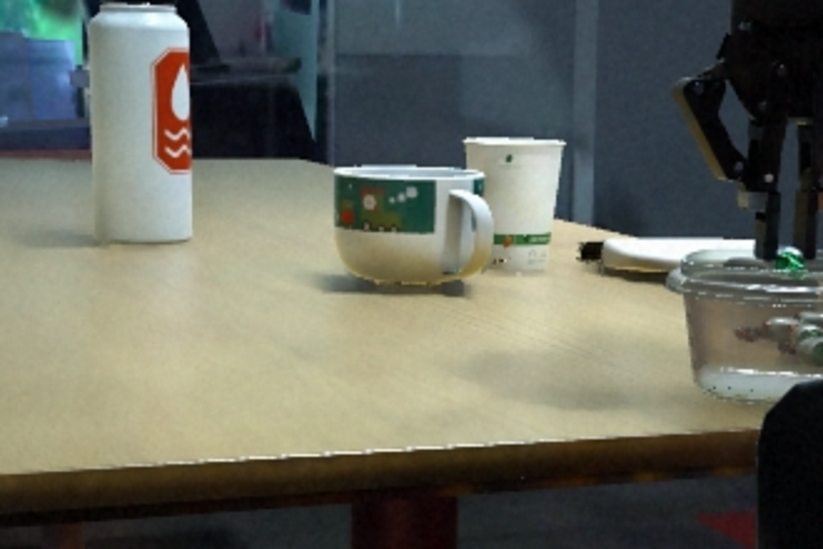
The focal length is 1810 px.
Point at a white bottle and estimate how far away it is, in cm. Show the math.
Position in the image: (135, 205)
Edges: (137, 3), (143, 244)
Apparent size = sqrt((143 - 137)**2 + (244 - 3)**2) = 241 px
Real size ~ 21.5 cm
Depth = focal length * real size / apparent size = 1810 * 21.5 / 241 = 161.5 cm
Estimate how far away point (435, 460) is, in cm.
86.0
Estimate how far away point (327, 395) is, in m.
0.978
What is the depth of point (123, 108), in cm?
163.3
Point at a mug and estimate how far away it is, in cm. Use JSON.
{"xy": [427, 223], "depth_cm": 138.6}
